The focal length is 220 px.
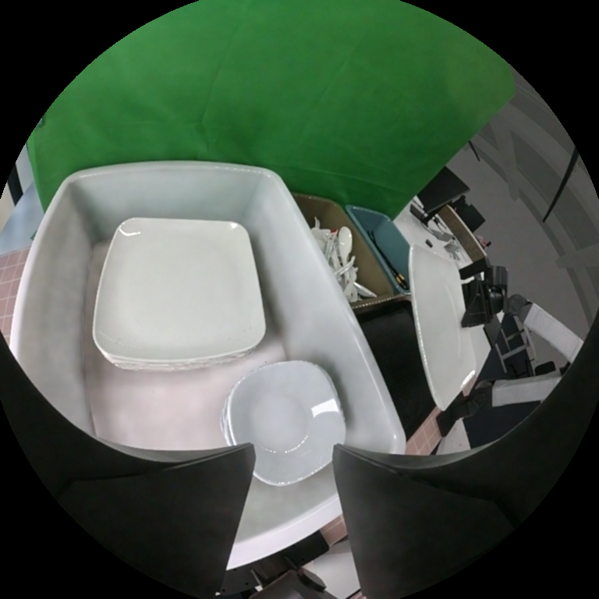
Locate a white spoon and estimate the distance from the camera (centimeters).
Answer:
(344, 242), 47.8 centimeters

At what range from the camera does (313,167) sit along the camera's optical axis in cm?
41.8

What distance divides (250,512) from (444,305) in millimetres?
402

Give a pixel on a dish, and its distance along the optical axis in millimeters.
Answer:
(307, 420), 226 millimeters

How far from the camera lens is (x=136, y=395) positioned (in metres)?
0.218

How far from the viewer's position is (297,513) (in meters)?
0.126

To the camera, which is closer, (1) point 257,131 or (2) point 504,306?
(1) point 257,131

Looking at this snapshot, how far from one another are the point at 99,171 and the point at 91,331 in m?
0.254

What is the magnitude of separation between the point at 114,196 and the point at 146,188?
0.061 m

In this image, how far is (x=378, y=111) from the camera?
0.994ft

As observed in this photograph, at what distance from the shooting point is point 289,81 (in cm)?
22.0

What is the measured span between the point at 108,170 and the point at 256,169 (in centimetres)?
27.0

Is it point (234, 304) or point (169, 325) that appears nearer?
point (169, 325)

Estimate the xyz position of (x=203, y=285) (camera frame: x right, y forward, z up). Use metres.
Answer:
(-0.139, 0.293, 0.021)

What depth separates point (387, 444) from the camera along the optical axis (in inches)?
7.99

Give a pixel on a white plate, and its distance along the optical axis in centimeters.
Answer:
(455, 372), 29.2 centimeters

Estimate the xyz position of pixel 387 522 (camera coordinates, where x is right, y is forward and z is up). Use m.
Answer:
(0.018, 0.025, -0.045)

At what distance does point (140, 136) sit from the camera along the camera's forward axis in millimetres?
207

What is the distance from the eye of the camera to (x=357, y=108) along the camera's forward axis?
0.958 feet

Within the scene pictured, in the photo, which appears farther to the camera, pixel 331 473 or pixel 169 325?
pixel 169 325
